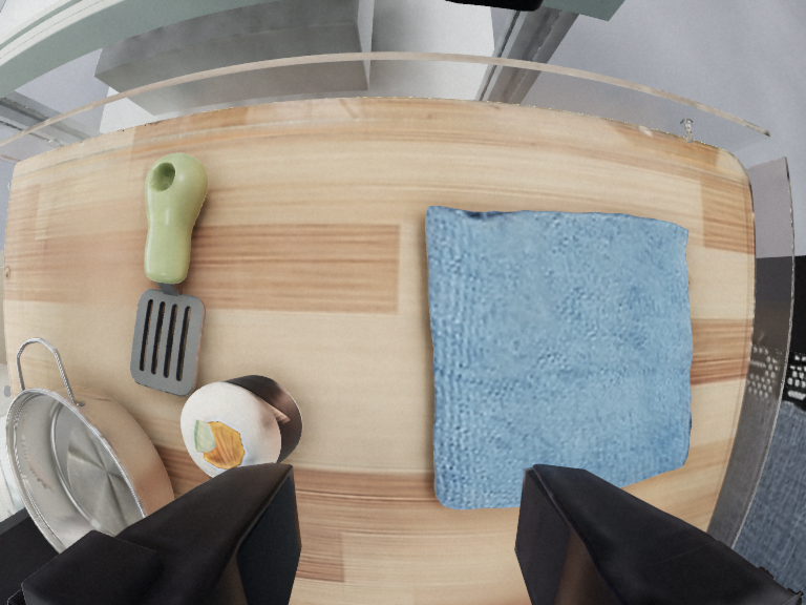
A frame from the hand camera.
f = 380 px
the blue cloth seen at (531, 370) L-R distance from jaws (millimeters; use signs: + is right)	43
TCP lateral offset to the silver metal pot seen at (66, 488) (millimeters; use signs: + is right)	-177
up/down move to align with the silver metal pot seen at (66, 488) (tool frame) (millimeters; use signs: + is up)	-60
